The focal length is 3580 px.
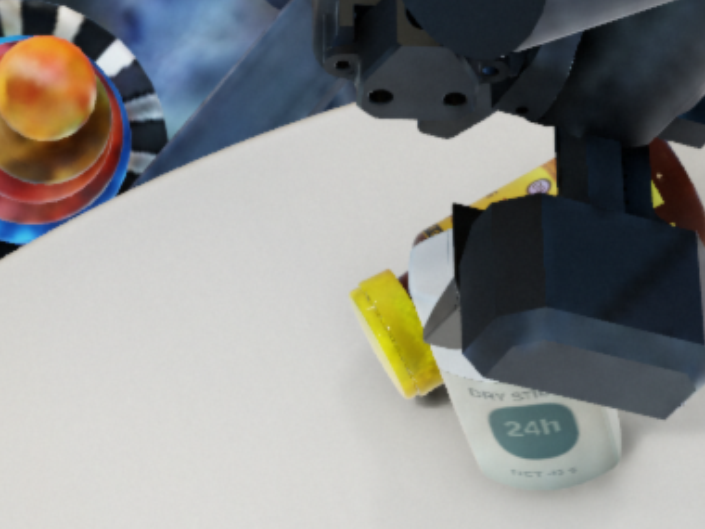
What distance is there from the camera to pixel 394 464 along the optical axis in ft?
3.682

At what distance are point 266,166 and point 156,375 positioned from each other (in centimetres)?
8.3

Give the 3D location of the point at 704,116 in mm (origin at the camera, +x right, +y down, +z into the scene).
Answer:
(89, -38, 905)

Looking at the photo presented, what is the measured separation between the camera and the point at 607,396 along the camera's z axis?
2.889 feet

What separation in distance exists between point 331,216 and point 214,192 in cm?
4.2

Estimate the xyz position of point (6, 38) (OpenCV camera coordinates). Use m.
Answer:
(-0.183, -0.119, 1.884)

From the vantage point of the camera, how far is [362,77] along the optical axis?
855mm

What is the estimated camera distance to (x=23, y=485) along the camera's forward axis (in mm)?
1146

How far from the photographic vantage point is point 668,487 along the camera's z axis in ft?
3.607

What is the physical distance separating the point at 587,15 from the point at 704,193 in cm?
36.5

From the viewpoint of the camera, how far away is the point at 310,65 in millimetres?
1953

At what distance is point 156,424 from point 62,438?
0.103 ft

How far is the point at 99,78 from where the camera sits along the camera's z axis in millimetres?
1864

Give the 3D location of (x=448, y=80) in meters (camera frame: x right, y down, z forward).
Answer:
(0.023, -0.044, 0.855)

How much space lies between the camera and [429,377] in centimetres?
110.4

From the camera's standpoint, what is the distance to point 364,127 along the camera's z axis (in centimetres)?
118.6

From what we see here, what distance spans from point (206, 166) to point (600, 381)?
340 millimetres

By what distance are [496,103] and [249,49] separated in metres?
1.044
